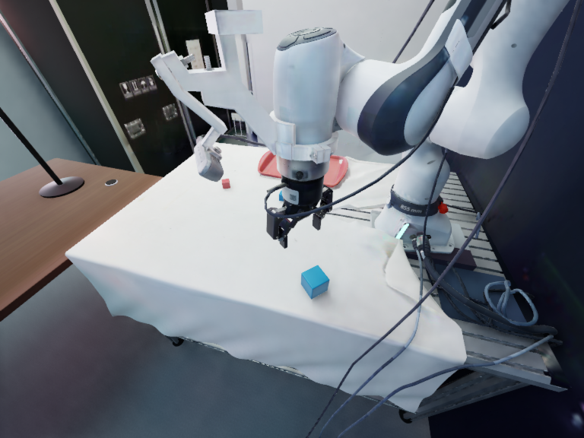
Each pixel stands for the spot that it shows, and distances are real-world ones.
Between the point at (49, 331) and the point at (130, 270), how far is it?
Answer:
1160 mm
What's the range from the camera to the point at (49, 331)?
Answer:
1193 mm
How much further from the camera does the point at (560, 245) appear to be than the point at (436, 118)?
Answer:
256 mm
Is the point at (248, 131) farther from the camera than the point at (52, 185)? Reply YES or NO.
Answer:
YES
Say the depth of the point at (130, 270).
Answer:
597 mm
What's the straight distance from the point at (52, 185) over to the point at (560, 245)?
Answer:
1677 mm
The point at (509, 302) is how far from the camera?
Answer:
529 mm
